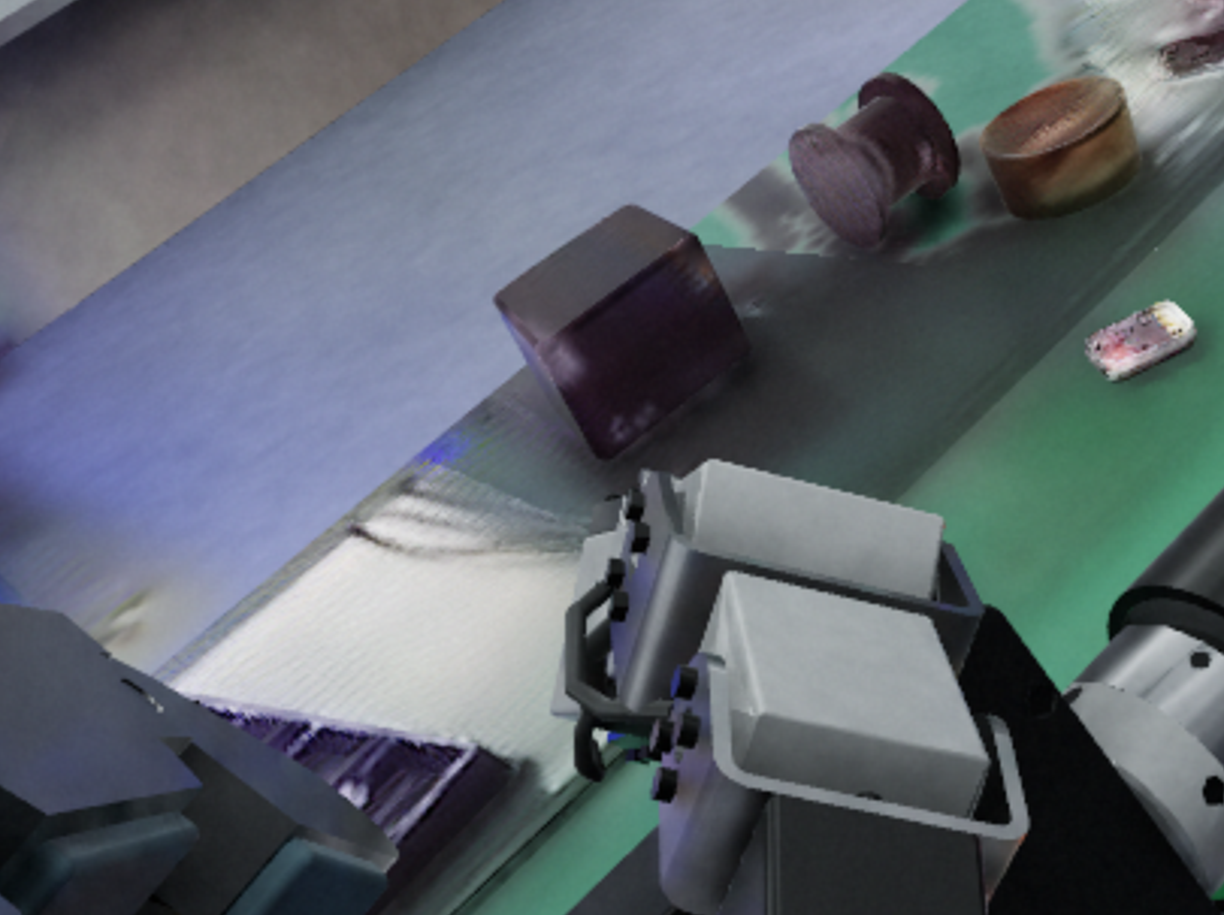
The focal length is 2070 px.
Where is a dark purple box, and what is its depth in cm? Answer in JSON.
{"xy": [627, 315], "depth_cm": 116.7}
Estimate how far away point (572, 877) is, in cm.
90.4
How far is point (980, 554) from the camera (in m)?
0.98
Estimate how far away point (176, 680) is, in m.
1.18
